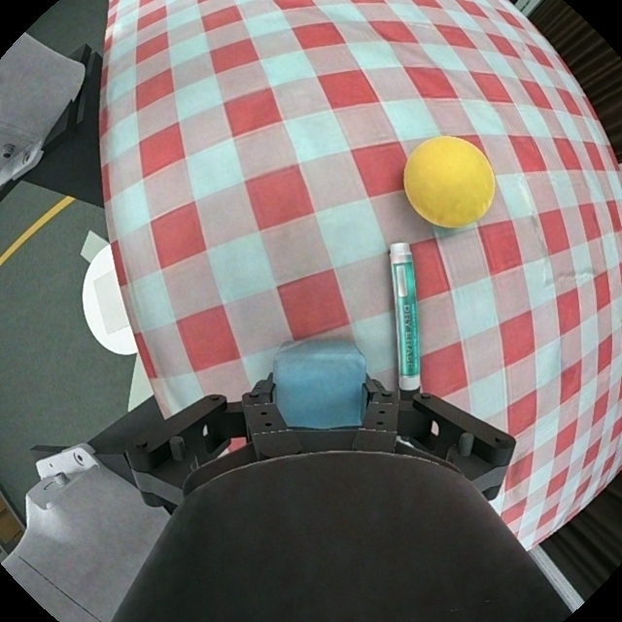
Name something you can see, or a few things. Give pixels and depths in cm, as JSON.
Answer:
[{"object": "teal marker", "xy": [407, 310], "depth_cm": 17.4}, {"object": "yellow ball", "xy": [437, 191], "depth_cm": 13.6}]

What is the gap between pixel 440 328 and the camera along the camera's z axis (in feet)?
0.626

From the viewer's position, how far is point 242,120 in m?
0.176

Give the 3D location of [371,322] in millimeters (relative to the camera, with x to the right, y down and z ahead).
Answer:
(43, 8, 190)

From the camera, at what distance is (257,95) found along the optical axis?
0.174 metres

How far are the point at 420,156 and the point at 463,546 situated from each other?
0.571 feet

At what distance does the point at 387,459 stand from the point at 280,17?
1.143 ft

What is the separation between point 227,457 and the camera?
7.5 centimetres

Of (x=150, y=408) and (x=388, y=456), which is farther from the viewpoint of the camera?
(x=150, y=408)

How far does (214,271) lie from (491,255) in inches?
8.44

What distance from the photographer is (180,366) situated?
0.192 m

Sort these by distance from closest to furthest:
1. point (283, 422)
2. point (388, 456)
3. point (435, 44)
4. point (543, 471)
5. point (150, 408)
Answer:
point (388, 456) < point (283, 422) < point (435, 44) < point (543, 471) < point (150, 408)

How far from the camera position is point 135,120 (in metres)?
0.174

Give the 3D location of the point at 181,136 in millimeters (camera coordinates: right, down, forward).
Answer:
(-106, -143, 177)

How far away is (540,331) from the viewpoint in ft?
0.629

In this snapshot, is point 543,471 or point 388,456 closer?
point 388,456

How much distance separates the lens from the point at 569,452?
20.6 centimetres

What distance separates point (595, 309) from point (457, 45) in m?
0.327
